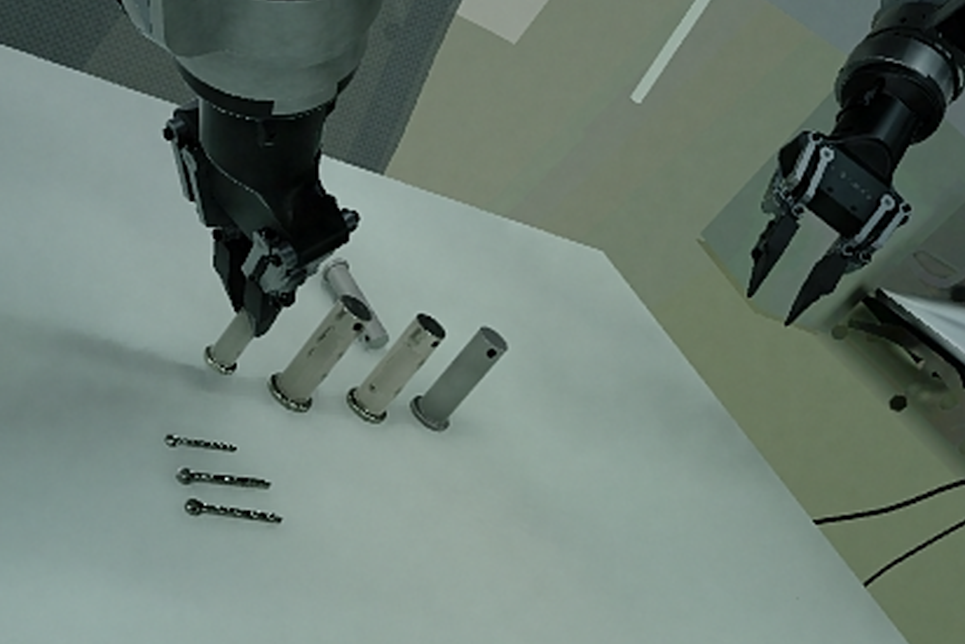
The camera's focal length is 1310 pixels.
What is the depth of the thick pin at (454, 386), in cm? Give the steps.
Physical span ≈ 6.7 cm
Edges: (421, 421), (502, 337)
Span in the image = sqrt((502 - 421)^2 + (421 - 337)^2) = 117 px
Depth = focal length * physical span / span in the image = 1310 * 6.7 / 117 = 75.0 cm
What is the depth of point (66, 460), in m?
0.55
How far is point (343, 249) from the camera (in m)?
0.87
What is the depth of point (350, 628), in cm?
57.9
